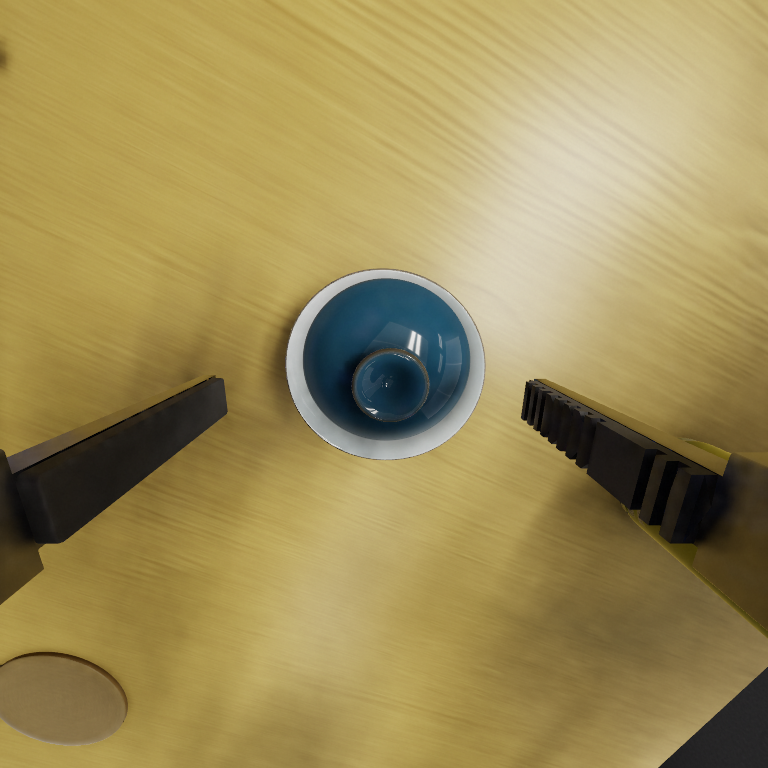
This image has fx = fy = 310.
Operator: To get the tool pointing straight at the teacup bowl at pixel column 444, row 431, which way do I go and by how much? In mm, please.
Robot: 31 right; 29 down
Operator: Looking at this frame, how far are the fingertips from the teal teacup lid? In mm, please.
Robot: 28
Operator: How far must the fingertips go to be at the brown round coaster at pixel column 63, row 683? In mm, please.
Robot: 359
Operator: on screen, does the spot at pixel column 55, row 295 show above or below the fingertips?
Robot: above
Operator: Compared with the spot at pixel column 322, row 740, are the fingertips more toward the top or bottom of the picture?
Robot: top
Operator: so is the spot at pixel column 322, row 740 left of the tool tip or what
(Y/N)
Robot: Y
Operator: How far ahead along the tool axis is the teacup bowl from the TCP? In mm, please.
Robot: 38
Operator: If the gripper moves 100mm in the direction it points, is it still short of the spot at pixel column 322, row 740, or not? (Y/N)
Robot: N
